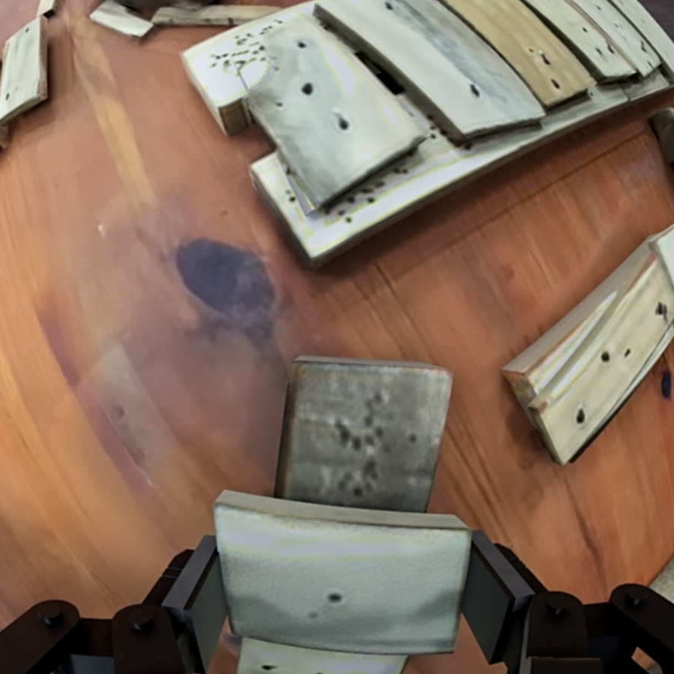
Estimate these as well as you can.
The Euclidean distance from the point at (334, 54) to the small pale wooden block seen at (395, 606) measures 19.6 cm.
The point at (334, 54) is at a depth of 12.4 cm.
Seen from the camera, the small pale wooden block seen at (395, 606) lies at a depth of 8.3 cm.
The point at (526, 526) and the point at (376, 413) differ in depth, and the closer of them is the point at (376, 413).
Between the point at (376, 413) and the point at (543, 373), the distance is 7.7 cm.
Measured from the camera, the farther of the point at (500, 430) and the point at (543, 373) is the point at (500, 430).
